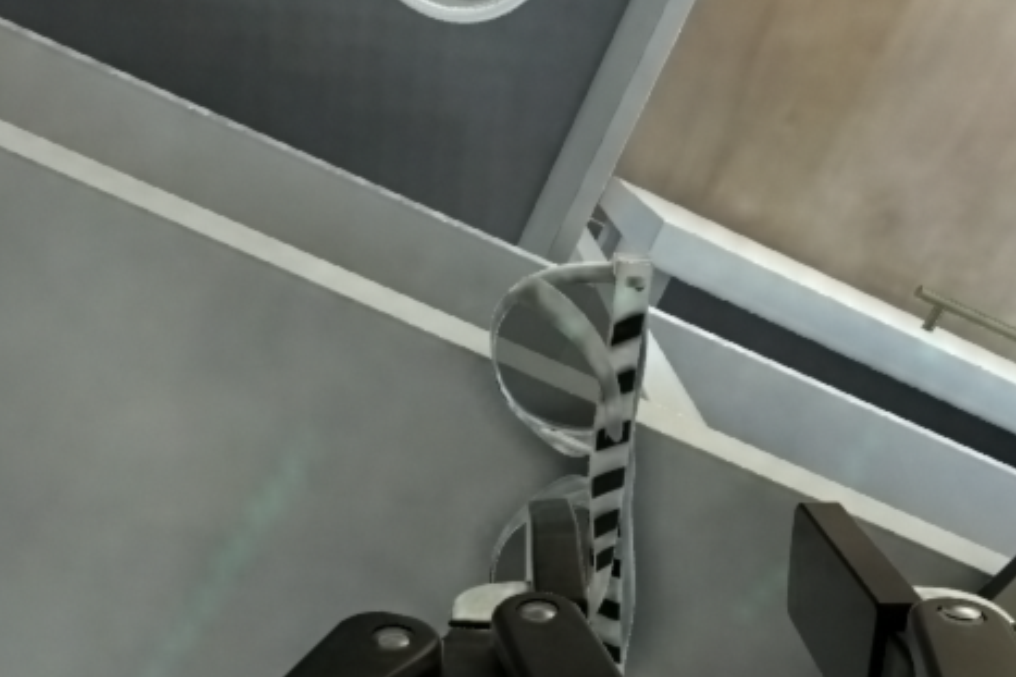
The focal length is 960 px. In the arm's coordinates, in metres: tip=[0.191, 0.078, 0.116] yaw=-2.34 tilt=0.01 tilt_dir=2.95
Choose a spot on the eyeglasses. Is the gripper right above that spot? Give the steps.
Eyeglasses: at (581, 340)
Going straight down, the gripper lands at: (627, 416)
Error right in the image ≈ -0.010 m
Error up in the image ≈ 0.018 m
Image right, in the arm's axes = (cos(yaw), sin(yaw)) = (cos(-2.34), sin(-2.34)) = (-0.696, -0.718)
Image up, in the arm's axes = (-sin(yaw), cos(yaw)) = (0.718, -0.696)
Move = error right · image right + error up · image up = -0.010 · (-0.696, -0.718) + 0.018 · (0.718, -0.696) = (0.020, -0.005) m
New position = tip + move = (0.191, 0.078) + (0.020, -0.005) = (0.211, 0.073) m
Length of the move = √(0.020² + (-0.005)²) = 0.021 m
Lined up (within 0.02 m)? 0.021 ≥ 0.02, so no
